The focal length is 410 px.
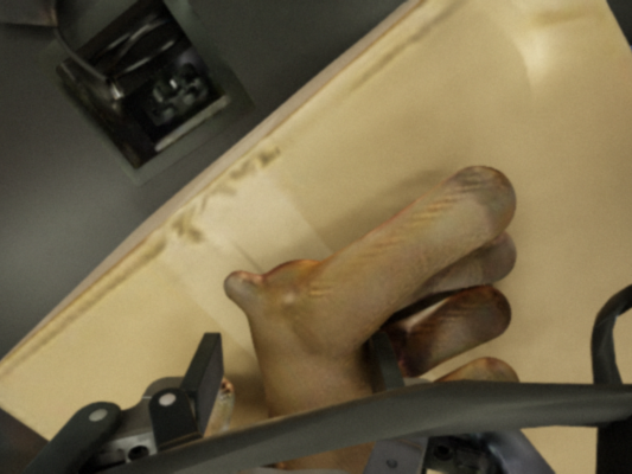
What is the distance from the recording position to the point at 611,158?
17.8 centimetres

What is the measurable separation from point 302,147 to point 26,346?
7.13 inches

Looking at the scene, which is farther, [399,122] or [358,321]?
[399,122]

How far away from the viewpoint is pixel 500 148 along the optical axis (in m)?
0.175

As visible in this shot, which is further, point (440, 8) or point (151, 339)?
point (151, 339)

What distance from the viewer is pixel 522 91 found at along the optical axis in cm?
16.6

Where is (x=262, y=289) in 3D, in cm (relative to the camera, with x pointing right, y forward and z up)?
(-2.1, 15.7, -2.1)

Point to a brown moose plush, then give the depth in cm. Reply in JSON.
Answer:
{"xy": [313, 338], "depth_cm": 14.3}

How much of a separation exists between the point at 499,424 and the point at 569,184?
171 millimetres

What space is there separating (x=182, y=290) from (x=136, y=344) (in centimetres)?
4.3

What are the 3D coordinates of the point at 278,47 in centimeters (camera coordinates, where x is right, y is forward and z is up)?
(-3.7, 39.6, 18.5)

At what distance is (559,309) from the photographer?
207 mm

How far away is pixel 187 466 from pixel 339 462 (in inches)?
5.84

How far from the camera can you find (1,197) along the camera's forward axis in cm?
45.3

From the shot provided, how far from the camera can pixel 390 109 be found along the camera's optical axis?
0.167m

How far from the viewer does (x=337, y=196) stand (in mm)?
181

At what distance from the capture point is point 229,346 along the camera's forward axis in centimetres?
21.3

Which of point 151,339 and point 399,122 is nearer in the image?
point 399,122
